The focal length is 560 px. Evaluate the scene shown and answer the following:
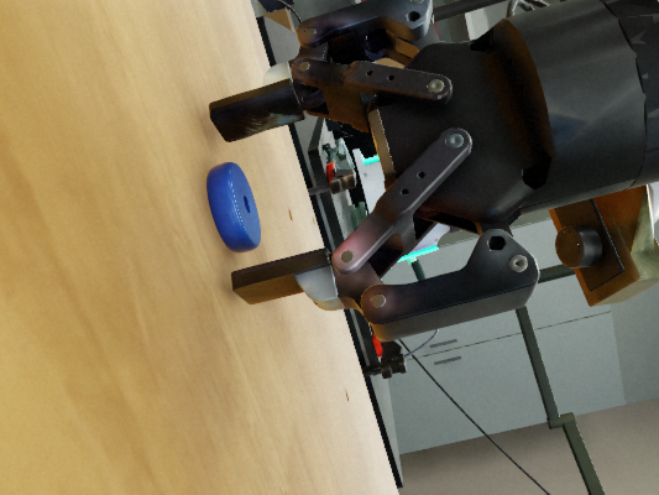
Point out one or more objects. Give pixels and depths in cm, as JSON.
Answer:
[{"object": "blue ring", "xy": [234, 220], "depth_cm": 22.0}]

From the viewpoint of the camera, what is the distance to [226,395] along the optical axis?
0.19 m

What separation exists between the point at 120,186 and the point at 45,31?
40mm

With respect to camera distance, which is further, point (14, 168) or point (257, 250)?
point (257, 250)

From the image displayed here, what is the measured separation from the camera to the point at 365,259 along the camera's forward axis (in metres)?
0.20

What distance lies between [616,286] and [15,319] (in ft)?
0.81

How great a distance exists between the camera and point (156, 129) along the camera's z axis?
0.615 feet

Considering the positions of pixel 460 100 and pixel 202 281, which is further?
pixel 460 100

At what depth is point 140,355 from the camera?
13.6 centimetres

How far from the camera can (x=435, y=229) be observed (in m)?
0.79

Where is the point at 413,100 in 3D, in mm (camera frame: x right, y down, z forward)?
(32, -57, 218)

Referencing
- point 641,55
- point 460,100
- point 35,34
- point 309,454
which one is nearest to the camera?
point 35,34

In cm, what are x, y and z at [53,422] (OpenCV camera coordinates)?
(-4.8, 3.1, 9.9)

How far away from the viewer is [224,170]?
0.23 metres

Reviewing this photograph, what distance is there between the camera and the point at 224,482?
16.7cm

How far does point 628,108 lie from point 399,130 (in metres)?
0.08

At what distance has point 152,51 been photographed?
20.5 centimetres

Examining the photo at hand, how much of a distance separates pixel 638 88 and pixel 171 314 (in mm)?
163
